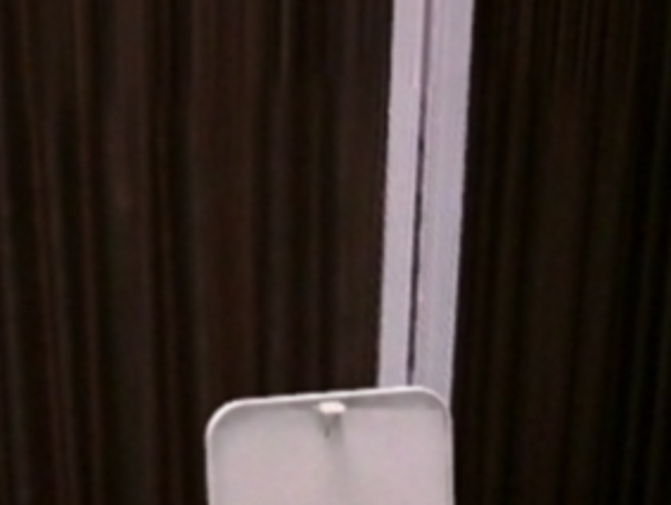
viewer distance to the spot at pixel <304, 454> - 56.6 cm
viewer distance to the spot at pixel <280, 425> - 56.2 cm
viewer distance to the spot at pixel <449, 489> - 58.2 cm
